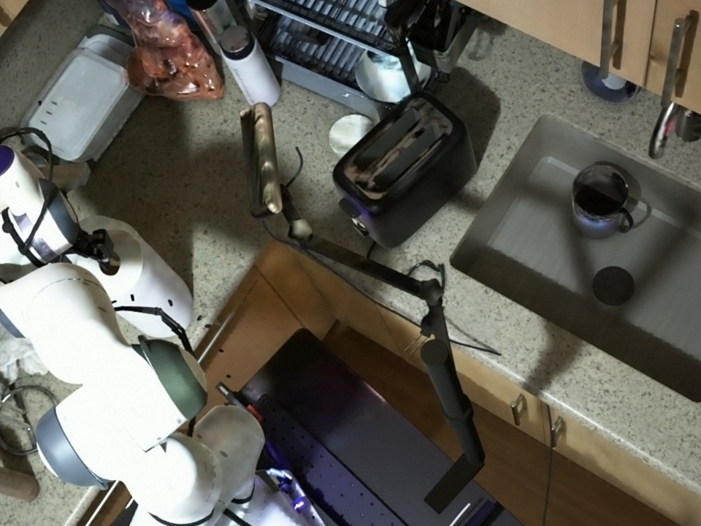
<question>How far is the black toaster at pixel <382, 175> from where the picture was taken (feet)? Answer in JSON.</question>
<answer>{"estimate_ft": 7}</answer>
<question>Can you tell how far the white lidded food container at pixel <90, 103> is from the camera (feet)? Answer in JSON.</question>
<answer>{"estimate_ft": 8}</answer>
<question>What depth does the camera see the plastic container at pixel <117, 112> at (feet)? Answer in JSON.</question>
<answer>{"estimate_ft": 8}</answer>
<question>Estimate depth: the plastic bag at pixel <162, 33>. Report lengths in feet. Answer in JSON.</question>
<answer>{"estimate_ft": 7}</answer>
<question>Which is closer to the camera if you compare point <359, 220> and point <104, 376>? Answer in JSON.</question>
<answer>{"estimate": "point <104, 376>"}</answer>
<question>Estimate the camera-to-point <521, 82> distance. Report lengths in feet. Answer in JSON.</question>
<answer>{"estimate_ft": 7}</answer>
